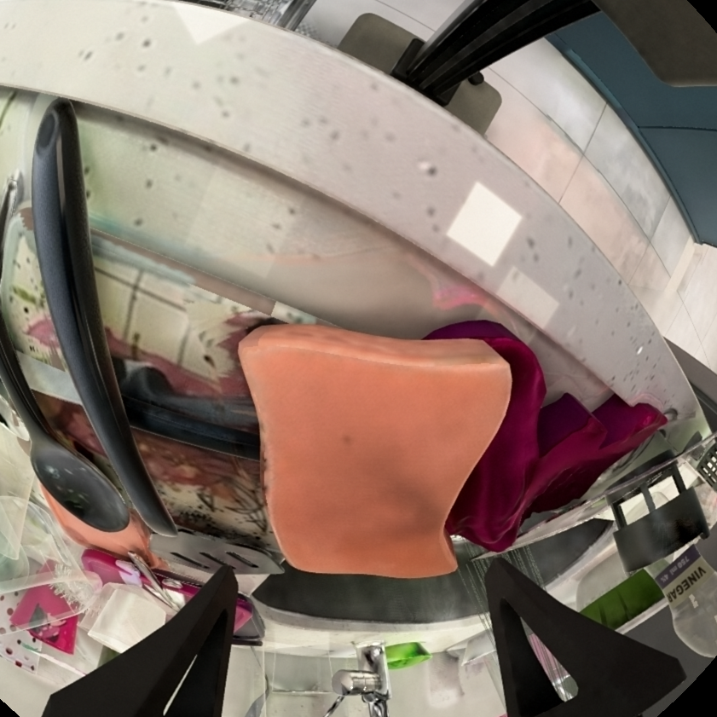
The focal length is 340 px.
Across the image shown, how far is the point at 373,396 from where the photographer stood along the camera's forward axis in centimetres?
10.4

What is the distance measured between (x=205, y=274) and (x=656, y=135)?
1.689 meters

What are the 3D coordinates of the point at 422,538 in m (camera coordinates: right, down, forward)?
(0.027, 0.074, 0.125)

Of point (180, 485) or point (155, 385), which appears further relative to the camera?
point (180, 485)

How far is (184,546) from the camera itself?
15.8cm

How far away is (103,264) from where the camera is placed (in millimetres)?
96

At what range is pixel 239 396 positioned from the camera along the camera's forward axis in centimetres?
13.0

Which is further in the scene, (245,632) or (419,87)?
(419,87)

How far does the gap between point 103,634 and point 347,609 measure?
30.7 centimetres

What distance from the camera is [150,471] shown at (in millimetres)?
146

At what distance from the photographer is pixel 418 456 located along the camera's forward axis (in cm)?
11.1

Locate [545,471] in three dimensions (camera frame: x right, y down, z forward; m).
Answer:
(0.096, 0.058, 0.149)

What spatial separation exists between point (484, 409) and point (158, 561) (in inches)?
10.50

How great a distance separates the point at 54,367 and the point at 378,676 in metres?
0.510

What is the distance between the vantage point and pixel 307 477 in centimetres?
11.5

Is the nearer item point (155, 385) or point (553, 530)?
point (155, 385)

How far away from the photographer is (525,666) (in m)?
0.068
